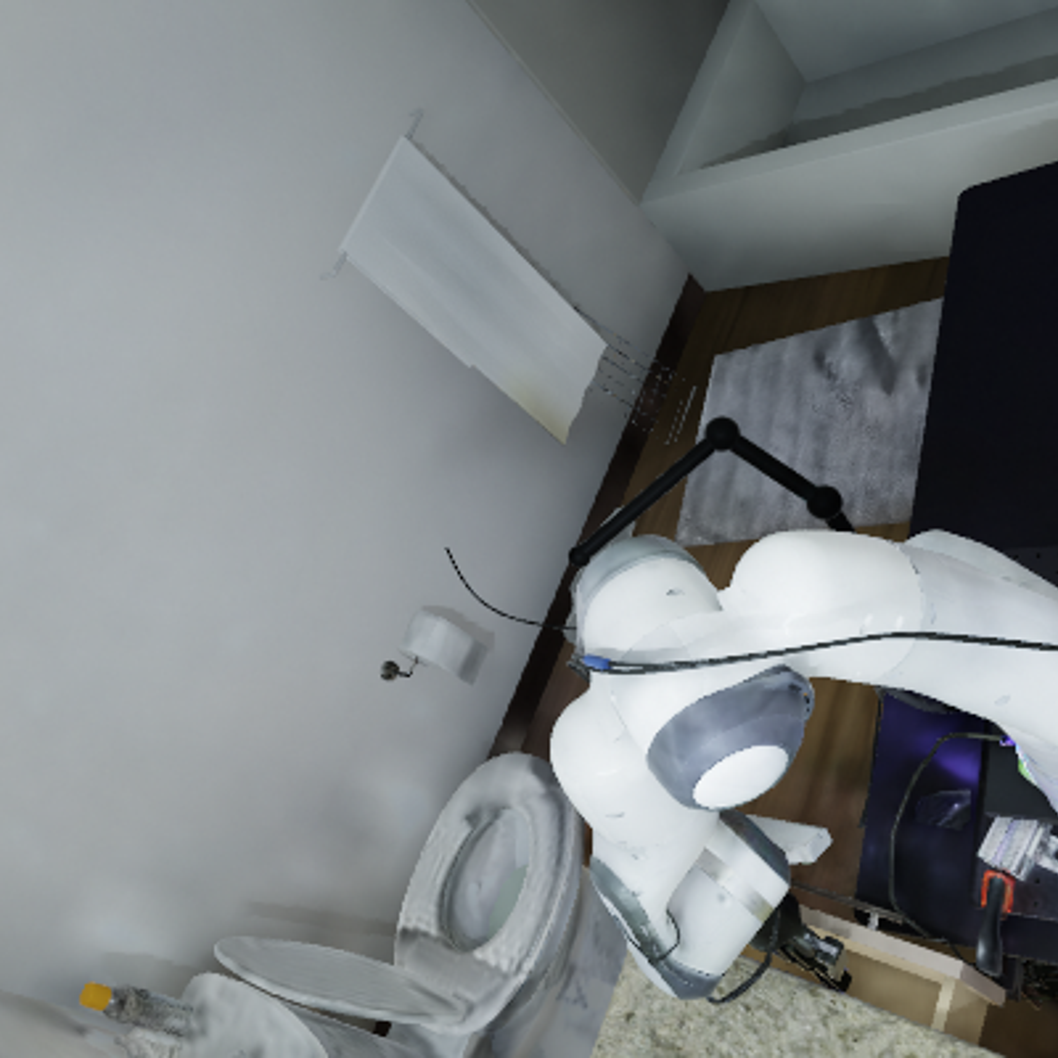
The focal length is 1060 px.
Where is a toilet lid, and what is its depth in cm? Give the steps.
Pixel: (302, 977)
Edge pixels: (214, 950), (463, 1012)
Size in the image = √((463 − 214)² + (1012 − 950)²) = 257 px
True size ≈ 44.7 cm
Distance = focal length × true size ÷ size in the image = 1060 × 44.7 ÷ 257 = 184.4 cm
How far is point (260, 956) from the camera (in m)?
1.828
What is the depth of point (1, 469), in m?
1.893
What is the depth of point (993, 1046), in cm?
175.3
